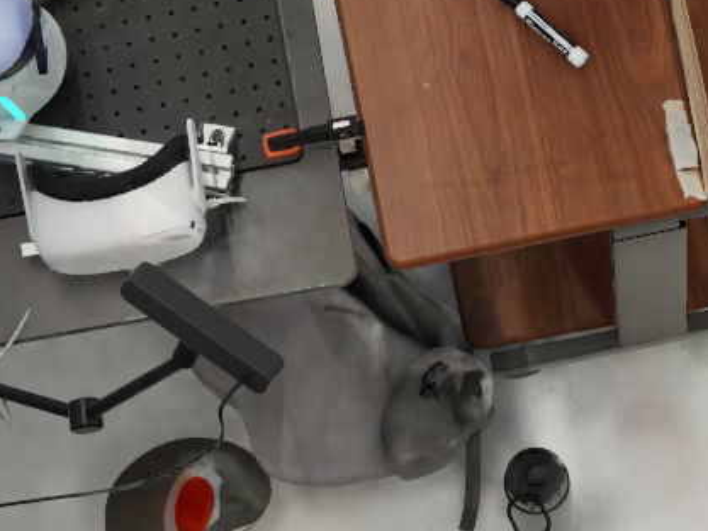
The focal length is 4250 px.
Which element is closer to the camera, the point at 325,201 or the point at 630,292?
the point at 325,201

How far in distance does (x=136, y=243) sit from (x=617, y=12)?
58.8 cm

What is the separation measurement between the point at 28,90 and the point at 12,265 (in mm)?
202

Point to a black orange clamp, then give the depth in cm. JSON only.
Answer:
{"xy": [345, 151], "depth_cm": 462.1}

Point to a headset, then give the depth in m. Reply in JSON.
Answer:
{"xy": [141, 204], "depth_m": 4.411}

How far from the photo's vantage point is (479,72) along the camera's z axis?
14.978 ft

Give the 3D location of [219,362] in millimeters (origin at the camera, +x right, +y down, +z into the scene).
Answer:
(-131, 94, 4135)

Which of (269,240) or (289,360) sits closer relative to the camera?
(269,240)

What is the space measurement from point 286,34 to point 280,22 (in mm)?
15

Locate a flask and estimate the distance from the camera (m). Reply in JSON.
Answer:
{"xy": [540, 506], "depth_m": 4.940}

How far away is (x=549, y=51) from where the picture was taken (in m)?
4.565

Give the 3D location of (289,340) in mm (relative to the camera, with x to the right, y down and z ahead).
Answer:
(-76, 88, 5003)

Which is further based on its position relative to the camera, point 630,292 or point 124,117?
point 630,292

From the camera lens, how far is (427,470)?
5178 mm

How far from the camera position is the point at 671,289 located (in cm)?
498.0

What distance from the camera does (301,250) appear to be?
14.932ft

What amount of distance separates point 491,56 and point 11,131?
52.2cm

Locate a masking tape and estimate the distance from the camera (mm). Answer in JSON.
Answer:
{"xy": [681, 133], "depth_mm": 4526}

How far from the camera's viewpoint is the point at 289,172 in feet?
15.009

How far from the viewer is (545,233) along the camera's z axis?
4.514 metres

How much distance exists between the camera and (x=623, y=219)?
4.512 meters
